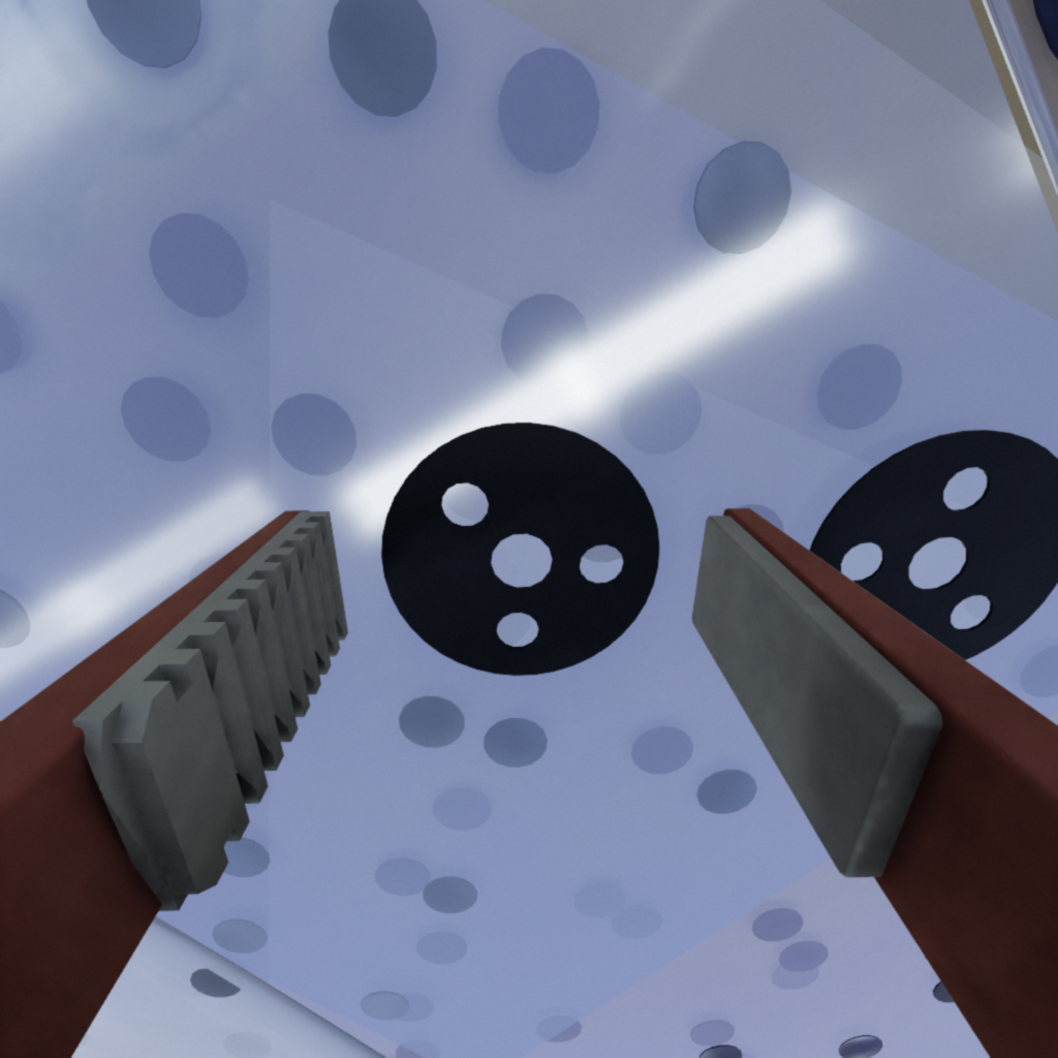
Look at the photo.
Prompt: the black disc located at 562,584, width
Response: 46mm

